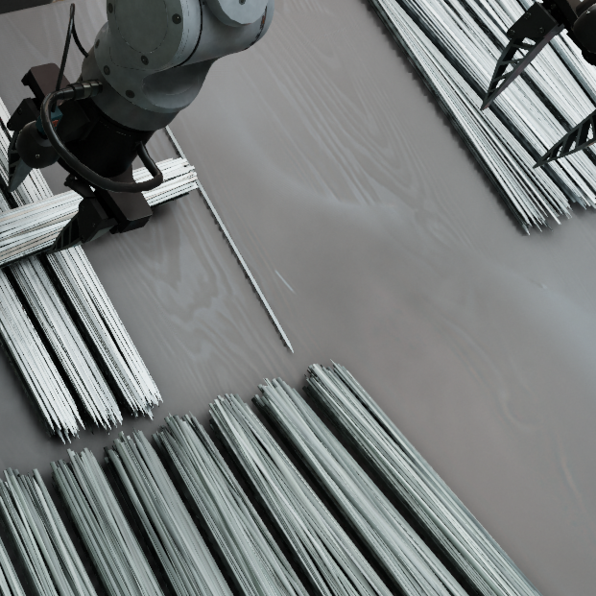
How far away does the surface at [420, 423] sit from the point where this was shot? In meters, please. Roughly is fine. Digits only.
1.8
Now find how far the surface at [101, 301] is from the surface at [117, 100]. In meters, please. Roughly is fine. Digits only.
0.2
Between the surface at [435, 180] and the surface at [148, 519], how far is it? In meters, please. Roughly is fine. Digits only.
0.5
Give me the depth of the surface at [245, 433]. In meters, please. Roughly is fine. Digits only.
1.7
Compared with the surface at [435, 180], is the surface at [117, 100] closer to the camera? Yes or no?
yes
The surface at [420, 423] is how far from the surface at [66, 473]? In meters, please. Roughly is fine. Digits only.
0.3
